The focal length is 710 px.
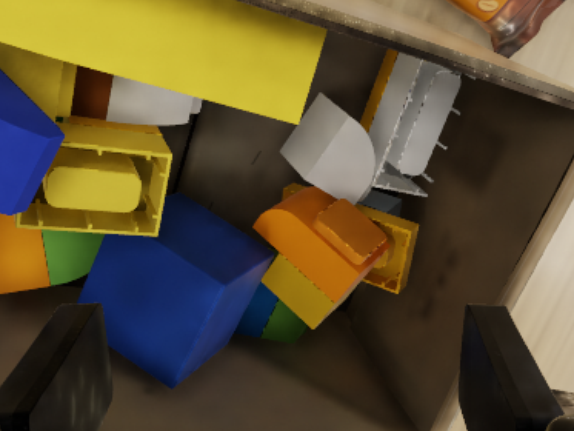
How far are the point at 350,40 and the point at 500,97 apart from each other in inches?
2.74

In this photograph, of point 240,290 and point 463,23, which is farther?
point 463,23

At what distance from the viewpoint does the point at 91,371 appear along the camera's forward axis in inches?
4.89

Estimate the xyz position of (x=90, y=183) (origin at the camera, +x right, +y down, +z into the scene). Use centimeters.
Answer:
(-6.5, -1.0, 24.0)

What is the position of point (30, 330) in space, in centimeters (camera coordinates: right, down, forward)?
(-10.2, 4.6, 28.3)

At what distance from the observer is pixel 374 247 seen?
293mm

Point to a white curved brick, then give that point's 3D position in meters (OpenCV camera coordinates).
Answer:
(316, 139), at (0.013, -0.032, 0.305)

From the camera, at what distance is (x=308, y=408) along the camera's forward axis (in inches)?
11.73

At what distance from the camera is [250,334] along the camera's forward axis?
0.33m

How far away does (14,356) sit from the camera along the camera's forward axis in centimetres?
26.6

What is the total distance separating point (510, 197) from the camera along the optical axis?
276 millimetres

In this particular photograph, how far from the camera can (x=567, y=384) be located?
0.49m

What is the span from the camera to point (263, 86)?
8.72 inches

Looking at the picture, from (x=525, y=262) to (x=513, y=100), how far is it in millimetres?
65

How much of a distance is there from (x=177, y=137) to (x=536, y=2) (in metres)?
0.17

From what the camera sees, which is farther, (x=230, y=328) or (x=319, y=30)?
(x=230, y=328)

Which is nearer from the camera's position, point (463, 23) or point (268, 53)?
point (268, 53)

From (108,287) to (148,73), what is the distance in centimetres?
9.8
